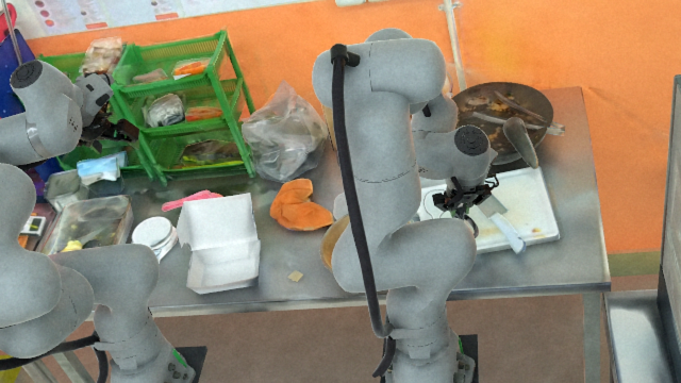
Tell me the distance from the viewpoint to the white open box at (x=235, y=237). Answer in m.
The white open box at (x=235, y=237) sits 1.98 m from the camera.
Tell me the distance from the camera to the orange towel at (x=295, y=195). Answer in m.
The camera sees the orange towel at (x=295, y=195) at a depth of 2.06 m.
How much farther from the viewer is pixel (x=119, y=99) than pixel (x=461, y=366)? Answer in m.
The difference in camera distance, pixel (x=119, y=99) minus pixel (x=461, y=366), is 0.52 m.
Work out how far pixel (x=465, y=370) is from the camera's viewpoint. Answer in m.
From where the picture was taken, pixel (x=465, y=370) is about 1.59 m away.
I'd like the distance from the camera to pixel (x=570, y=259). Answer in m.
In this image, the depth of pixel (x=570, y=259) is roughly 1.77 m.
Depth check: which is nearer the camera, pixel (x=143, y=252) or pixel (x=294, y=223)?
Of pixel (x=143, y=252) and pixel (x=294, y=223), the one in front from the camera's view is pixel (x=143, y=252).
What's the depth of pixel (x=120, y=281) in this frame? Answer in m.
The camera is separated from pixel (x=120, y=281) by 1.48 m.
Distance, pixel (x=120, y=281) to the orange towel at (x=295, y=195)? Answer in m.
A string stretched from pixel (x=120, y=281) to the orange towel at (x=295, y=195) would measure 0.67 m.
